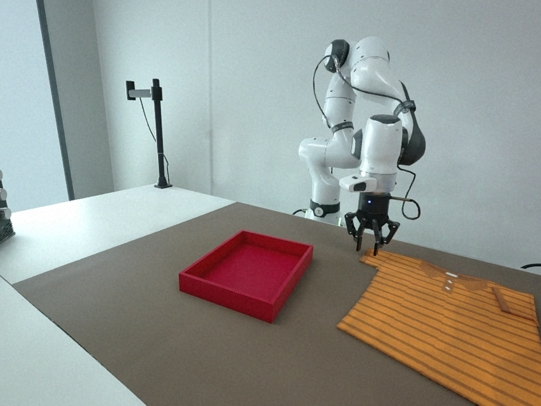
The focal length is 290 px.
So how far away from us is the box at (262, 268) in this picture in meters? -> Measured from the camera, the box at (262, 268) is 0.719 m away.
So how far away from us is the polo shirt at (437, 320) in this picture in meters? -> Measured from the camera, the polo shirt at (437, 320) is 0.573 m away.
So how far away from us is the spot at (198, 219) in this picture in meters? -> Measured from the camera, the spot at (198, 219) is 1.025 m away.
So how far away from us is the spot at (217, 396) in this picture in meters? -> Measured from the camera, the spot at (217, 396) is 0.392 m away.
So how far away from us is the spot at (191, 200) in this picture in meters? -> Measured from the camera, the spot at (191, 200) is 1.244 m away.
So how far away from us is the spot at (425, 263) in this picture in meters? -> Measured from the camera, the spot at (425, 263) is 0.795 m away.
